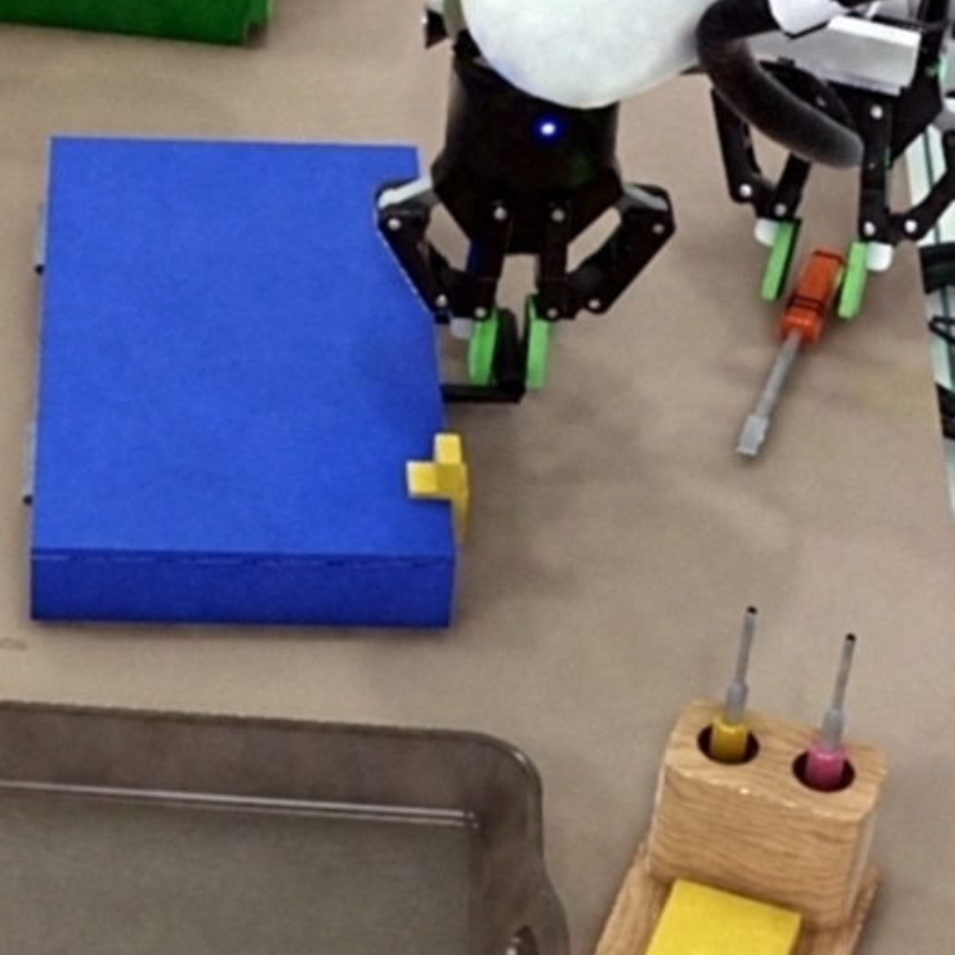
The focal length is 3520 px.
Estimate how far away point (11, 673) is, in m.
1.48
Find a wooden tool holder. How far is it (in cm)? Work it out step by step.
Pixel: (706, 874)
Endpoints: (640, 843), (862, 921)
Apparent span = √((862 − 640)² + (921 − 843)²) = 235 px
Physical span ≈ 9.3 cm
Distance from the camera = focal length × physical span / apparent span = 3520 × 9.3 / 235 = 139.3 cm
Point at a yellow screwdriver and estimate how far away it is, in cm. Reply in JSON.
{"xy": [722, 749], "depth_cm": 135.5}
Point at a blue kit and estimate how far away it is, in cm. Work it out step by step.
Pixel: (317, 480)
Endpoints: (38, 377), (526, 390)
Apparent span = √((526 − 38)² + (390 − 377)²) = 488 px
Physical span ≈ 21.8 cm
Distance from the camera = focal length × physical span / apparent span = 3520 × 21.8 / 488 = 157.2 cm
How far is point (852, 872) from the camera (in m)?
1.36
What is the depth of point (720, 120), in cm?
167.2
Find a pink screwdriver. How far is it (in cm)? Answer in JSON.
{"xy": [831, 746], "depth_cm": 133.7}
